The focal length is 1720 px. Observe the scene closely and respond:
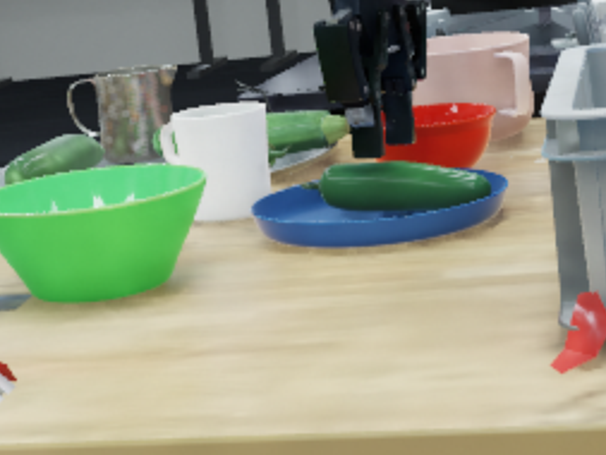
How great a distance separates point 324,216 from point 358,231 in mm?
126

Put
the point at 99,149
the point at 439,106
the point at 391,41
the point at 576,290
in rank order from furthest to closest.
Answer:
the point at 99,149 → the point at 439,106 → the point at 391,41 → the point at 576,290

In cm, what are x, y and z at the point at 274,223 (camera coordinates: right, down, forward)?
(-2.0, -0.2, 118.6)

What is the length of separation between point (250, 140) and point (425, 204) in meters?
0.149

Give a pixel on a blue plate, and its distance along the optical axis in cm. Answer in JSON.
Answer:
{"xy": [307, 219], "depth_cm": 127.5}

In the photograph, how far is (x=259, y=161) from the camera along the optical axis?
1307mm

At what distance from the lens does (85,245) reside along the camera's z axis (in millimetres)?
1060

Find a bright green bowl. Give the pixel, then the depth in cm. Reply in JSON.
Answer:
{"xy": [97, 262], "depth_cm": 107.0}

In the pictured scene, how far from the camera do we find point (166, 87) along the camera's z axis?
163.7 centimetres

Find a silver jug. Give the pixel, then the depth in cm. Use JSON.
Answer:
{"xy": [144, 87], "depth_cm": 161.8}

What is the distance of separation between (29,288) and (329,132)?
1.550ft

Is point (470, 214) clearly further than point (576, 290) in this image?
Yes

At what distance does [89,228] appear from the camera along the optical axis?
1.053 metres

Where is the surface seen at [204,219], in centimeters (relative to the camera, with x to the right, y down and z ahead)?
(-7.5, -0.6, 130.8)

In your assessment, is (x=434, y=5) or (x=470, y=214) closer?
(x=470, y=214)

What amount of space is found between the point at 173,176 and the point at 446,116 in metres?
0.330

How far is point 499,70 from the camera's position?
1.486 m

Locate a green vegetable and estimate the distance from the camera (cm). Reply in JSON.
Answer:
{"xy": [389, 195], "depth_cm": 124.4}

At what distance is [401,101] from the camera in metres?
1.264

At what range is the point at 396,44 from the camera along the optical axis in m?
1.245

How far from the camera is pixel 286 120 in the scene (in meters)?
1.540
